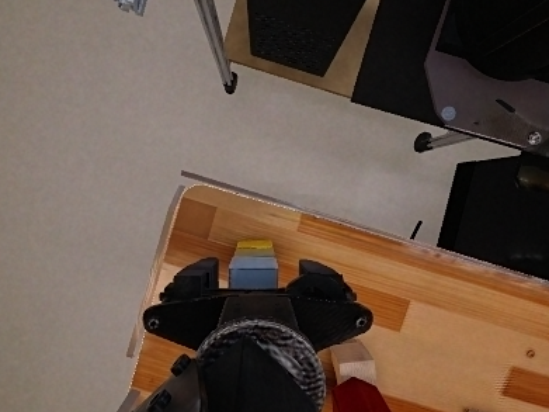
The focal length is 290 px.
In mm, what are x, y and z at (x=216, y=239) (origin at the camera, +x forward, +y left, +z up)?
(256, 52, -30)

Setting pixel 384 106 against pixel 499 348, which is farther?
pixel 499 348

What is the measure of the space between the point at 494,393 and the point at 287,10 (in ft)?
1.684

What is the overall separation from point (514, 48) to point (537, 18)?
27mm

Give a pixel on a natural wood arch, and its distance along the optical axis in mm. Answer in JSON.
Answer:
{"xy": [344, 356], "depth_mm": 246}

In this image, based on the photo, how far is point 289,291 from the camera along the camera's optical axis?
0.439ft

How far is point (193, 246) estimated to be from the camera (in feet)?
0.838

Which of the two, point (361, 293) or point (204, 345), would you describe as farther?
point (361, 293)

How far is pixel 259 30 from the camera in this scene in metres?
0.499

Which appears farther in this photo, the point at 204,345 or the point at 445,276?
the point at 445,276

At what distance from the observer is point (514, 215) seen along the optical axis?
611 mm

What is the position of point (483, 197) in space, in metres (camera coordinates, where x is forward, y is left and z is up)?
(0.702, -0.482, 0.019)

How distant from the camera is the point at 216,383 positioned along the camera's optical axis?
0.065 meters

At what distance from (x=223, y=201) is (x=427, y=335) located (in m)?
0.220

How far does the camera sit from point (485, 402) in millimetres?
277

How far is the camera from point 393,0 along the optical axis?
211 millimetres

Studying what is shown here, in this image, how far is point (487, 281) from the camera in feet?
0.888

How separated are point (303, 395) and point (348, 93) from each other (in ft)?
2.070
